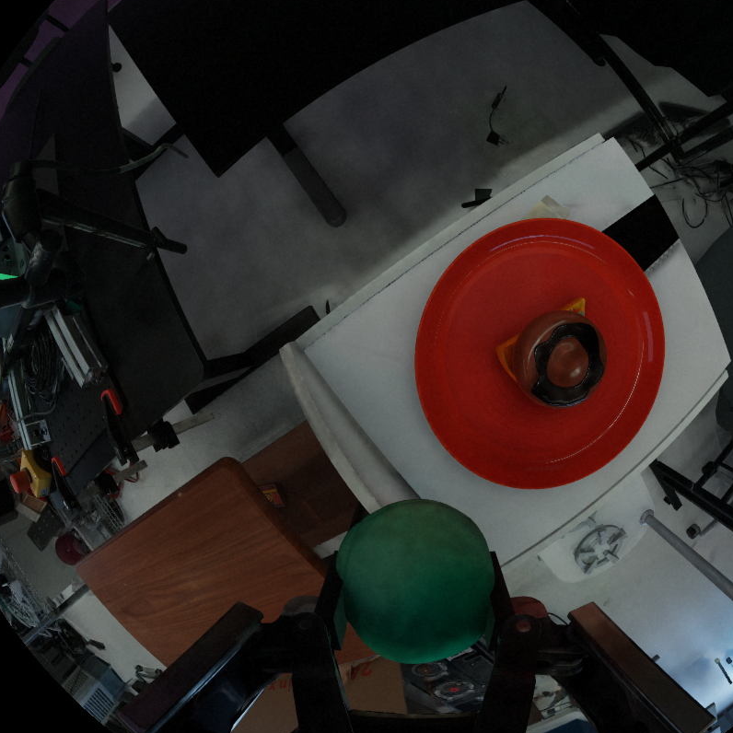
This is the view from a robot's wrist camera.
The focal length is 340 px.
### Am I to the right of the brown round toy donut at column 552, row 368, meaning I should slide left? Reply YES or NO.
NO

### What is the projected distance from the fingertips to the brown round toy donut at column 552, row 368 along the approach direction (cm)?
7.0 cm

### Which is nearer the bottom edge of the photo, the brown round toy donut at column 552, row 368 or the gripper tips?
the gripper tips

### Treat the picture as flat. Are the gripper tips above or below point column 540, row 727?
above

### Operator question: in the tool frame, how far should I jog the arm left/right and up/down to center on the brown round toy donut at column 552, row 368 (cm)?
right 7.8 cm, up 7.2 cm

